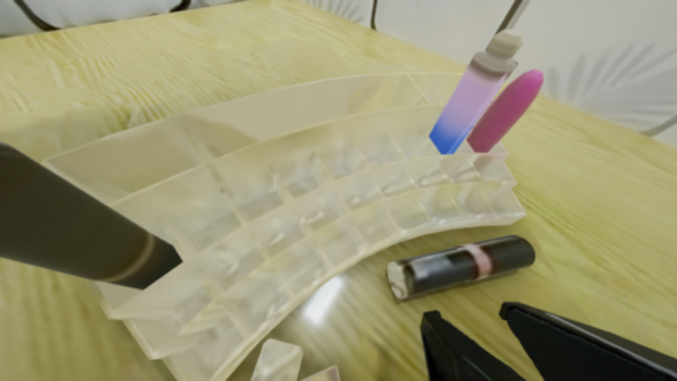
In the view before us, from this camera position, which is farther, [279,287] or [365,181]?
[365,181]

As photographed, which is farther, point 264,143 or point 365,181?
point 365,181

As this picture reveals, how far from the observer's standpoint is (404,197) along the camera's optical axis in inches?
4.96

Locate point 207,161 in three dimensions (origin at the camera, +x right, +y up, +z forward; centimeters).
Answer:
(-6.1, 1.3, 9.7)

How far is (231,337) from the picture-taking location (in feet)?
0.30

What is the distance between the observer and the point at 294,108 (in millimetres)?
155

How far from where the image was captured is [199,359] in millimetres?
86

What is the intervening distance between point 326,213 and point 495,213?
0.11 m

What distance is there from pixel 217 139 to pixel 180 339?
0.367ft

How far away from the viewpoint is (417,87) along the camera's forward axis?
0.511ft

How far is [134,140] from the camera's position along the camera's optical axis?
110 mm

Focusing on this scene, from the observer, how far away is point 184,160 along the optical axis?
0.14 m

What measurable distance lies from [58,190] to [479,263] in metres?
0.16

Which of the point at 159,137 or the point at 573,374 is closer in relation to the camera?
the point at 573,374

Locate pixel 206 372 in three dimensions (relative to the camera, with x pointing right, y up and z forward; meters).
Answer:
(-0.054, -0.074, 0.084)

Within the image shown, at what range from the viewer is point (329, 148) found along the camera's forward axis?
0.451 ft

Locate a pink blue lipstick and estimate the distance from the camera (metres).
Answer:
(471, 89), 0.113 metres

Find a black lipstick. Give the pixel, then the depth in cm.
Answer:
(437,277), 10.1 cm

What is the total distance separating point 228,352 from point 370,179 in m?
0.11
